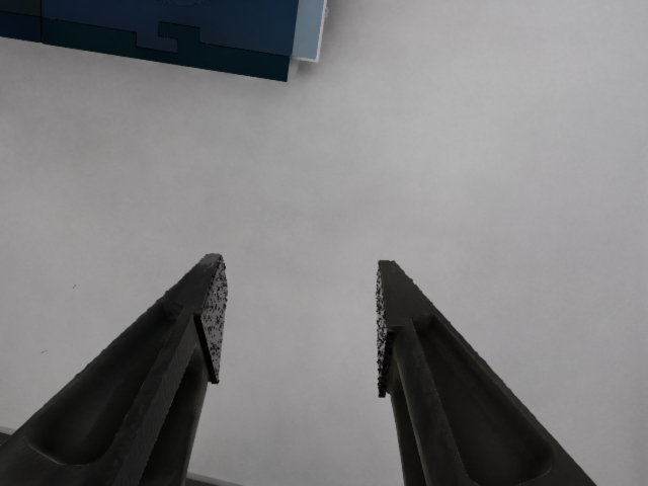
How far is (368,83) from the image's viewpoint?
0.977 ft

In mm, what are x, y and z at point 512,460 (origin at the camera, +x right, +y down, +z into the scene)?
(27, 31, 78)

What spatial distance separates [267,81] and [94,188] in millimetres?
120

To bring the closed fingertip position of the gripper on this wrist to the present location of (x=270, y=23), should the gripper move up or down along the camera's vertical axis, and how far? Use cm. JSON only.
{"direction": "up", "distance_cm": 9.4}

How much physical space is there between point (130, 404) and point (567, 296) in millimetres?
310

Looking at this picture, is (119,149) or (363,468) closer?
(119,149)

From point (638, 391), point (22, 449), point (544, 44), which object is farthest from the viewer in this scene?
point (638, 391)

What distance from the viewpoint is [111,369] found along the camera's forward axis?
0.09 metres

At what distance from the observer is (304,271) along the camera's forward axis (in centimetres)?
33.1

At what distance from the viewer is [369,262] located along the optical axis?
12.97 inches

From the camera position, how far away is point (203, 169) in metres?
0.31

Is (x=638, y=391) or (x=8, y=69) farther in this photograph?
(x=638, y=391)

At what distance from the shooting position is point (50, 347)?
348 millimetres

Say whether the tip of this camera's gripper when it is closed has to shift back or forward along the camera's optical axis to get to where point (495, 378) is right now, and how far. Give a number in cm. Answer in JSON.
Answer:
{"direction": "back", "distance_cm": 3.9}

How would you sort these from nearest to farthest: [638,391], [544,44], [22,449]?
[22,449] < [544,44] < [638,391]

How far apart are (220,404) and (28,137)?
0.663ft

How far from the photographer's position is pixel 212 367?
112 mm

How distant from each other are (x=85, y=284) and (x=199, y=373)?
0.26 m

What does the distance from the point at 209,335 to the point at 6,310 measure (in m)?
0.29

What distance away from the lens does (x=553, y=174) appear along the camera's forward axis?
1.026 feet

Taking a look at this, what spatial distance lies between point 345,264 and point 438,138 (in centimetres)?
9.3

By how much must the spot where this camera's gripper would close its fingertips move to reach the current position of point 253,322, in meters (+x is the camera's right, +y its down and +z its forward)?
(-0.039, 0.043, 0.217)

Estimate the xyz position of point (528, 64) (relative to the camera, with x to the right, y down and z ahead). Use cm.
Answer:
(11.1, -9.8, 29.4)

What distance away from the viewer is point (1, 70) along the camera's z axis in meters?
0.30

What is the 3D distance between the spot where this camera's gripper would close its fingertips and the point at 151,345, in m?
0.04

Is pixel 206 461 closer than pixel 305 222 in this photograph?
No

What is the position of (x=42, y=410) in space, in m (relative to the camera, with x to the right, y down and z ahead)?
(-0.041, 0.024, 0.078)
